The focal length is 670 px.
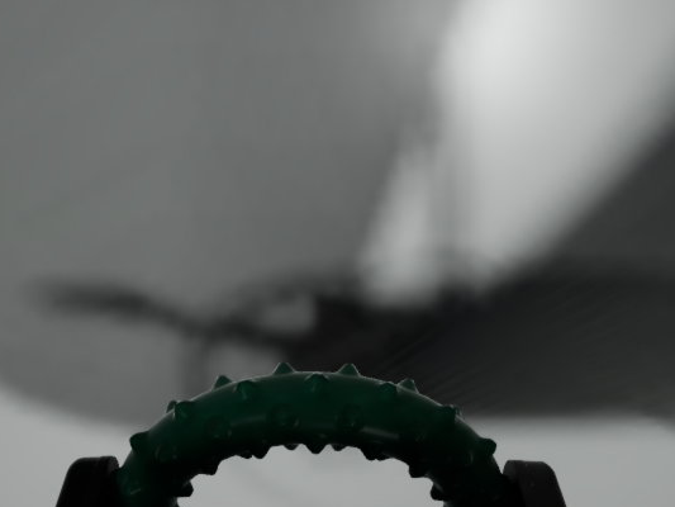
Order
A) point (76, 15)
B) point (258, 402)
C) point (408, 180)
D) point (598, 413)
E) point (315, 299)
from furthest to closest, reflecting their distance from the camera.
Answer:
1. point (598, 413)
2. point (315, 299)
3. point (408, 180)
4. point (76, 15)
5. point (258, 402)

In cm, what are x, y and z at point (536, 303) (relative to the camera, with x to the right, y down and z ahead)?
(6.4, 1.6, 21.9)

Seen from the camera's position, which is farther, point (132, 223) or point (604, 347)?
point (604, 347)

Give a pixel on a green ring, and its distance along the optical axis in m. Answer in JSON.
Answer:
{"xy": [423, 434], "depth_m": 0.088}

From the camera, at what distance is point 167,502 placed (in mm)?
96

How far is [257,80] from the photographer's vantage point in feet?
0.572

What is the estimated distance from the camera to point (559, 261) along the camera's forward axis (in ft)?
0.690

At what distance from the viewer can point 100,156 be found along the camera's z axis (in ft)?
0.607

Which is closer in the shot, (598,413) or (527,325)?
(527,325)

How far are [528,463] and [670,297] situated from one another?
0.472 feet

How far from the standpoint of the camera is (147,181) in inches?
7.47

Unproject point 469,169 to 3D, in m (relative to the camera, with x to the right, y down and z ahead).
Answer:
(0.037, -0.024, 0.191)

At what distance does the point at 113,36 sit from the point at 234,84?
33 mm

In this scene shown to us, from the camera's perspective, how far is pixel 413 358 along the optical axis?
0.231 metres

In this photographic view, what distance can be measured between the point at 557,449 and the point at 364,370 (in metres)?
0.086

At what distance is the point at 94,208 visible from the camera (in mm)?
194

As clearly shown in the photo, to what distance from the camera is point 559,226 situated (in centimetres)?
20.3

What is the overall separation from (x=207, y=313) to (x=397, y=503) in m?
0.121
